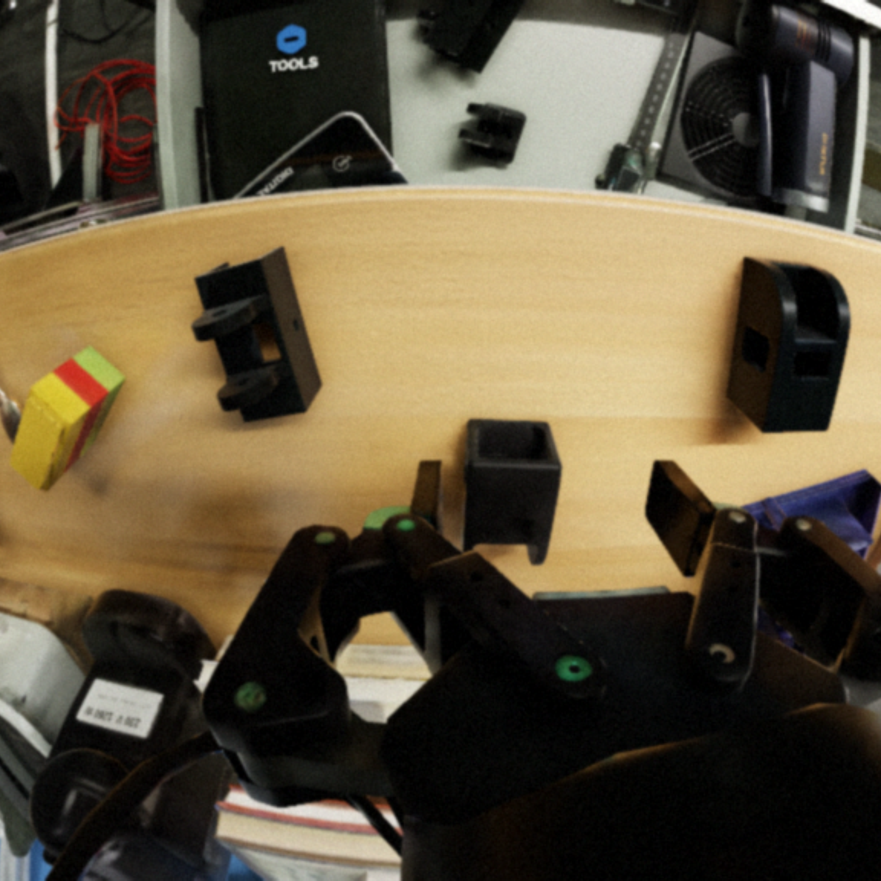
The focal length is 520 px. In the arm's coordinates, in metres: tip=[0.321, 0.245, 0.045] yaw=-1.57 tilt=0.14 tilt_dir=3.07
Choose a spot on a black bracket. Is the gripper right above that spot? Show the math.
Black bracket: pixel (467, 49)
Where the gripper would land: (516, 361)
Error right in the image: about -0.026 m
Error up in the image: about 0.183 m
Image right, in the arm's axes = (cos(yaw), sin(yaw)) = (cos(-1.57), sin(-1.57)) = (0.001, -1.000)
Image up, in the arm's axes = (-sin(yaw), cos(yaw)) = (1.000, 0.001)
Move = error right * image right + error up * image up = -0.026 * (0.001, -1.000) + 0.183 * (1.000, 0.001) = (0.183, 0.026) m
Target = tip + move = (0.321, 0.245) + (0.183, 0.026) = (0.504, 0.271) m
Length of the move = sqrt(0.183^2 + 0.026^2) = 0.185 m
Lined up (within 0.02 m)? 0.185 >= 0.02, so no
